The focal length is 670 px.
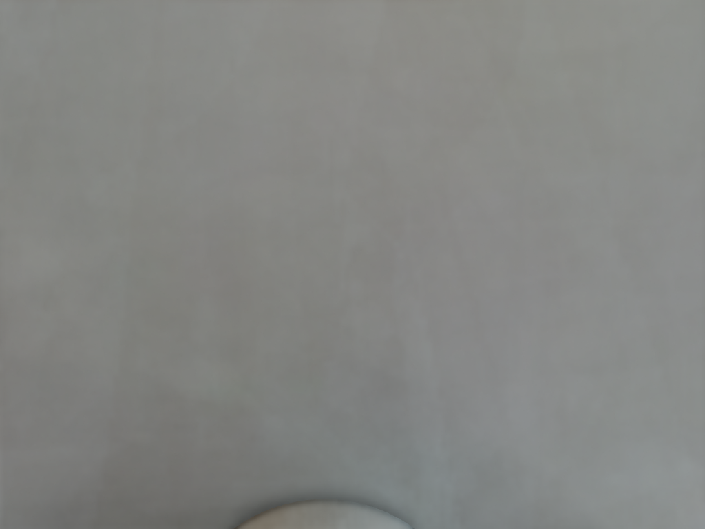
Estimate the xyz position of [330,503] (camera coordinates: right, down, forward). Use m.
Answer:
(-0.003, 0.030, 0.083)

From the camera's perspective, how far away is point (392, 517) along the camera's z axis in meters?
0.08

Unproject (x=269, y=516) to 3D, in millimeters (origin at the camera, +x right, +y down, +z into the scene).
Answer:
(-10, 31, 82)

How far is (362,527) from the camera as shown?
78mm

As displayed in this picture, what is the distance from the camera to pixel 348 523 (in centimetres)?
7.8

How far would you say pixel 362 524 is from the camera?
0.08 m

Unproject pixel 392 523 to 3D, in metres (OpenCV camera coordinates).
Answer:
(0.005, 0.032, 0.082)

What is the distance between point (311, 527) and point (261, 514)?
1.0 cm

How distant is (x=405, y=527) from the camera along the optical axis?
83mm

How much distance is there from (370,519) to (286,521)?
1.0 cm

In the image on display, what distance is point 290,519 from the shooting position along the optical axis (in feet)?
0.26

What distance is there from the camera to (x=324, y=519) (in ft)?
0.26

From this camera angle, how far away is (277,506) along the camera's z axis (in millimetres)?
85

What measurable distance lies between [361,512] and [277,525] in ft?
0.03

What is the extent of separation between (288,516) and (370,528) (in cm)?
1.0

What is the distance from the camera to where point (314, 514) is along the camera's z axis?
0.262 ft
